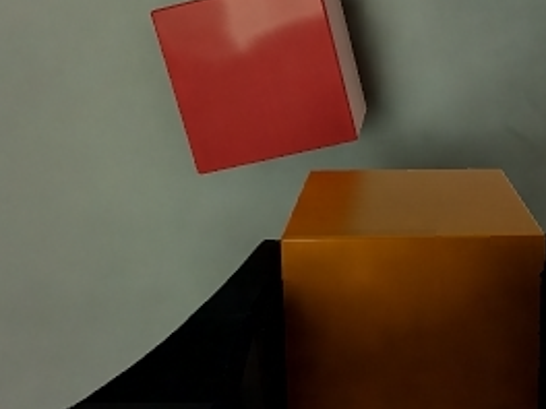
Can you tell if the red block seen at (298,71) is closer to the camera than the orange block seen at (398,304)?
No
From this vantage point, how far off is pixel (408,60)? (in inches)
7.2 inches
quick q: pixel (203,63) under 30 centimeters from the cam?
Yes
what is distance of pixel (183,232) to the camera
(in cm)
21.4 centimeters
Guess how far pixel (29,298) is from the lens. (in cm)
23.2 centimeters
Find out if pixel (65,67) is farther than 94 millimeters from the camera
Yes
